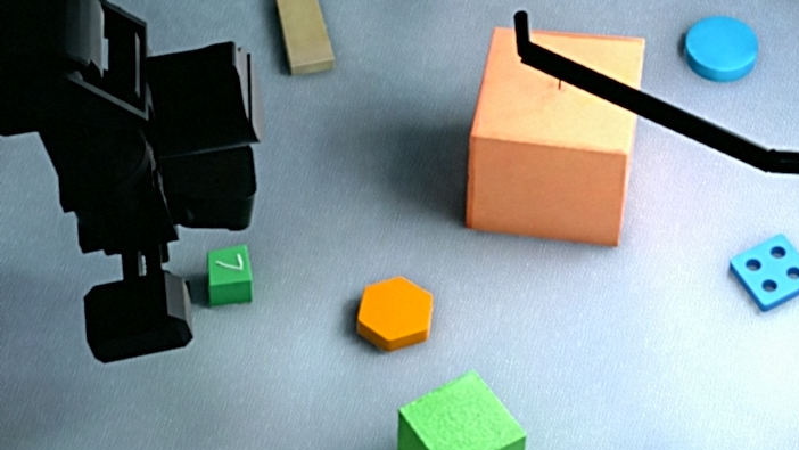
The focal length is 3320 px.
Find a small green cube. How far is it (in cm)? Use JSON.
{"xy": [236, 278], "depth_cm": 215.5}
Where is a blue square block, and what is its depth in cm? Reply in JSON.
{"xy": [759, 279], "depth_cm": 219.8}
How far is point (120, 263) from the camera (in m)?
2.19
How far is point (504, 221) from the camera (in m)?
2.21
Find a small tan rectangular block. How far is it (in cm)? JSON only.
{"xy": [310, 58], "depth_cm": 228.5}
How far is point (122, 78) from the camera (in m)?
1.92
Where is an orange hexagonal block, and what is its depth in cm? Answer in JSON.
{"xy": [384, 313], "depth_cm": 215.8}
